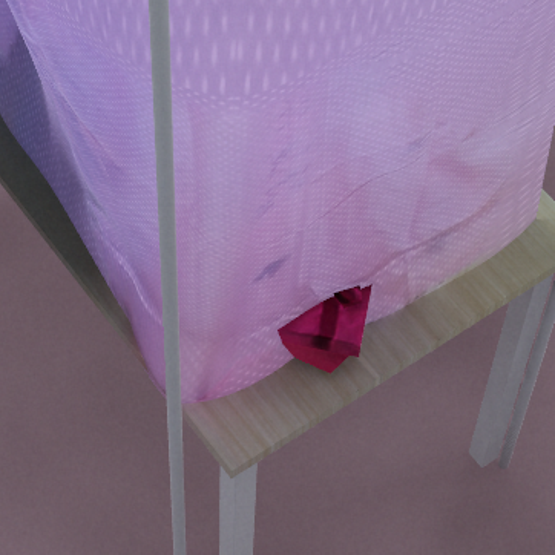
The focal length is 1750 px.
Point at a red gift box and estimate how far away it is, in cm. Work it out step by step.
Position in the image: (334, 328)
Opposite edges: (320, 303), (355, 357)
Size in the image = √((355 − 320)² + (357 − 303)²) = 64 px
True size ≈ 9.0 cm
Distance = focal length × true size ÷ size in the image = 1750 × 9.0 ÷ 64 = 246.1 cm
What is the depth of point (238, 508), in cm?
265.1
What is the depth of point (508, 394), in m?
3.028
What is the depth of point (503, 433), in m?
3.173
